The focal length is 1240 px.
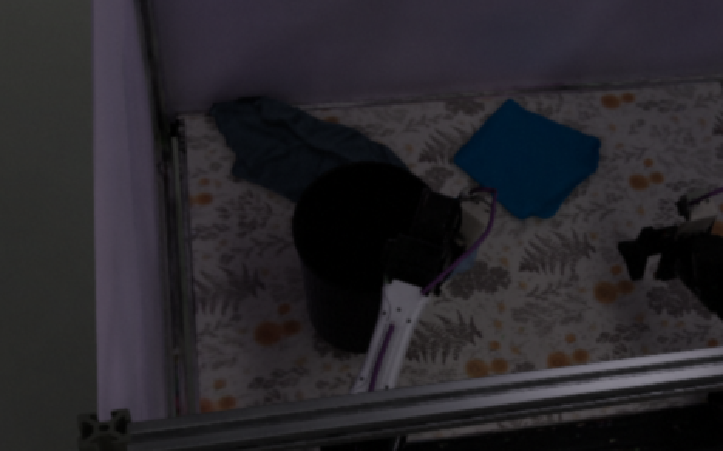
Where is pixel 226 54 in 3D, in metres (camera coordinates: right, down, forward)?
(-0.248, -0.316, 2.322)

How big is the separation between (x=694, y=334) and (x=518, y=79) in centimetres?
64.2

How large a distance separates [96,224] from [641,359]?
0.523 meters

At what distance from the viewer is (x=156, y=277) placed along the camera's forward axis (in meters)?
2.144

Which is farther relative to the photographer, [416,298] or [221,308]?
[221,308]

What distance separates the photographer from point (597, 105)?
247.7cm

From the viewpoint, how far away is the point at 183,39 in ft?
7.450

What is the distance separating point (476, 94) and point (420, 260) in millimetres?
926

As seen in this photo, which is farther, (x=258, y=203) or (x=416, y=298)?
(x=258, y=203)

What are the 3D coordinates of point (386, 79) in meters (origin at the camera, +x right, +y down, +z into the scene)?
(0.050, -0.288, 2.446)

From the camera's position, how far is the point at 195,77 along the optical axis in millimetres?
2368

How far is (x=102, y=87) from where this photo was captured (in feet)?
4.575

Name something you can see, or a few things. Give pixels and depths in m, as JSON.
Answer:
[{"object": "bright blue folded cloth", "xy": [538, 164], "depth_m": 2.378}]

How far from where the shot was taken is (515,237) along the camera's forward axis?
2.304 metres

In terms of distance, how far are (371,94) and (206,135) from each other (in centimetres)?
33.5

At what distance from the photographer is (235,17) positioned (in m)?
2.238

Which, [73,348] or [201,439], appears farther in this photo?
[73,348]

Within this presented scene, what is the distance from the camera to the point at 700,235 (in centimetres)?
184.7
